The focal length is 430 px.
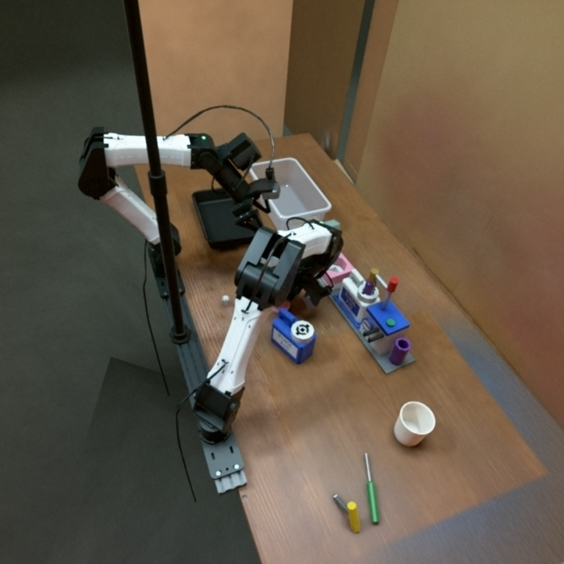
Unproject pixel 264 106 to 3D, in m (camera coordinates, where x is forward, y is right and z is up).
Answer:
(2.055, -0.085, 0.831)

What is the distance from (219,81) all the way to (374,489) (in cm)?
169.9

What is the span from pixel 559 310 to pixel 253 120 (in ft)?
5.22

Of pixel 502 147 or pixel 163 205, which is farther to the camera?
pixel 502 147

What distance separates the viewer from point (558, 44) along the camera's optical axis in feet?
2.72

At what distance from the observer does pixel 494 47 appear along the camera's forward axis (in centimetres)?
95.9

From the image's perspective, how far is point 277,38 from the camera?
1.85m

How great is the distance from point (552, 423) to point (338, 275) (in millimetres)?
637

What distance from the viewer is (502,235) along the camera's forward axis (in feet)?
3.48

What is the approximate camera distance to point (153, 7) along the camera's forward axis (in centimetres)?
160.1

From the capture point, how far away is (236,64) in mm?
1865

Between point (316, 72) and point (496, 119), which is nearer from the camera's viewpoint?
point (496, 119)

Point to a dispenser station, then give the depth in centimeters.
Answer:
(383, 331), 107.3 centimeters

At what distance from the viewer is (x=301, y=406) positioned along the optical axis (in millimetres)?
1025

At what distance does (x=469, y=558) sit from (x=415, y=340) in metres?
0.51

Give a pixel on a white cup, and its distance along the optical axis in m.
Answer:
(416,422), 0.997 m

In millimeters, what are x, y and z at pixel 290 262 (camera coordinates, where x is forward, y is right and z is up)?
(771, 15, 34)

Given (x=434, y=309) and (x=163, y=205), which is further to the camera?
(x=434, y=309)

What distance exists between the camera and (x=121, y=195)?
3.306 feet

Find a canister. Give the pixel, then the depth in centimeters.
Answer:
(286, 330), 107.2 centimeters
